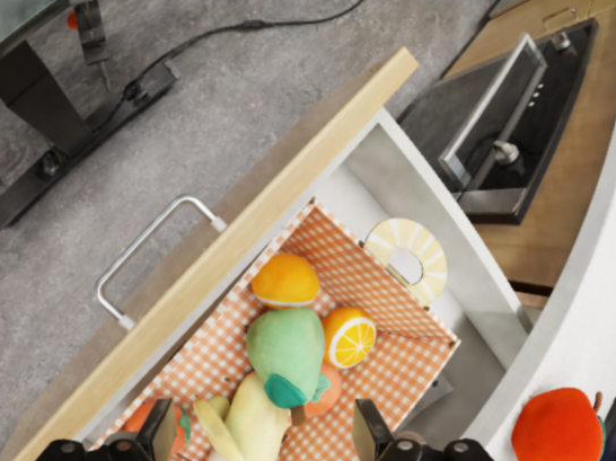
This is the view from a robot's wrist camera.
Q: I'm trying to figure out how much farther back the point at (291, 112) is than the point at (130, 442). Any idea? A rough figure will do.
A: Around 40 in, I think.
Q: I'm trying to figure out how much farther back the point at (389, 52) is than the green pear plush toy at (287, 357). Any idea? A rough figure will do.
A: Around 38 in, I think.
Q: The yellow plush toy at (251, 440) and the point at (29, 130): which one is nearer to the camera?
A: The yellow plush toy at (251, 440) is closer.
Q: The half orange plush toy at (348, 327) — depth? A rough figure will do.
A: Its depth is about 13 in.
